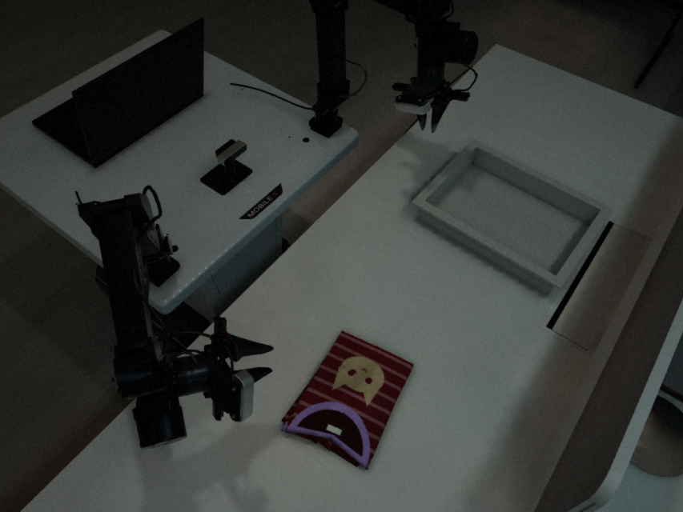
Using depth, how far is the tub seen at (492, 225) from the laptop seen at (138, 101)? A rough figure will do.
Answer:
About 3 feet.
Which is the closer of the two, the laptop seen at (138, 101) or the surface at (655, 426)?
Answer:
The surface at (655, 426).
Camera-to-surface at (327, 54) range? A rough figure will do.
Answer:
About 4 feet.
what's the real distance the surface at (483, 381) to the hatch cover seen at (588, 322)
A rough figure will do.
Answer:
About 1 foot.
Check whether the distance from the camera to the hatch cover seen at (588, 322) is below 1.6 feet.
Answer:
No.
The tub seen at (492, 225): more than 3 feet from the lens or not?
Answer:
Yes.
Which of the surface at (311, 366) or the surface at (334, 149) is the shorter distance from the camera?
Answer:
The surface at (311, 366).
